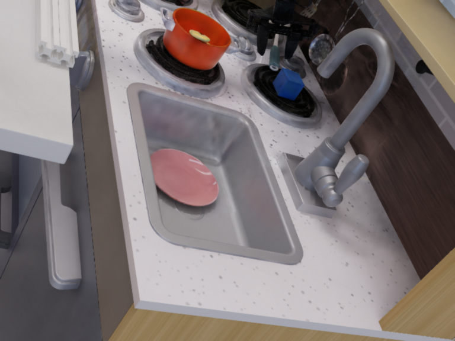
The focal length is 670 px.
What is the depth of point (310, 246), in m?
0.75
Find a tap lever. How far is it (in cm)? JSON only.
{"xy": [353, 173], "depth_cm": 74.5}
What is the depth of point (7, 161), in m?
1.22
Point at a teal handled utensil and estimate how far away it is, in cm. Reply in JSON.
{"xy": [276, 60], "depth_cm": 99.3}
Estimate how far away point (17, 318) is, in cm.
94.3
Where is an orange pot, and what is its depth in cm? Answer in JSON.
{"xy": [190, 57], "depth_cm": 86.1}
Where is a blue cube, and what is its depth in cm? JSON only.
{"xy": [287, 86], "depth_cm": 93.4}
